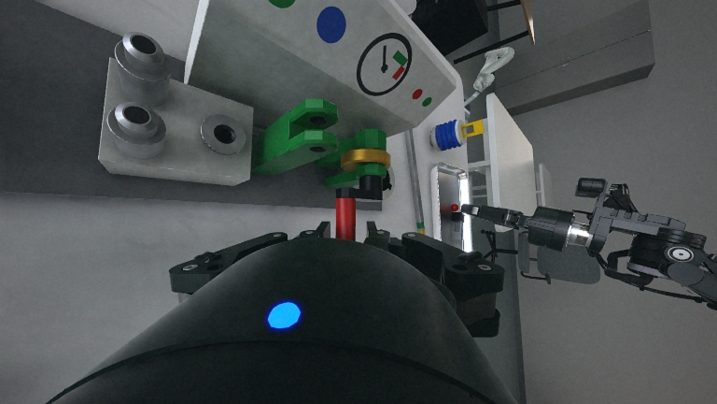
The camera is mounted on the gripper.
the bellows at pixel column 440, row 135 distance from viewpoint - 0.435m
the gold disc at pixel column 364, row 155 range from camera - 0.182m
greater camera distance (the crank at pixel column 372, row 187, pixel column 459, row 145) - pixel column 459, row 145
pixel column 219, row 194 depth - 0.175m
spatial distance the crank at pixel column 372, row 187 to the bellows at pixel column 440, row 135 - 0.318m
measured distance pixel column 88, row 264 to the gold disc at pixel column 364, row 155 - 0.197m
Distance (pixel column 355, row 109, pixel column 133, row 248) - 0.189m
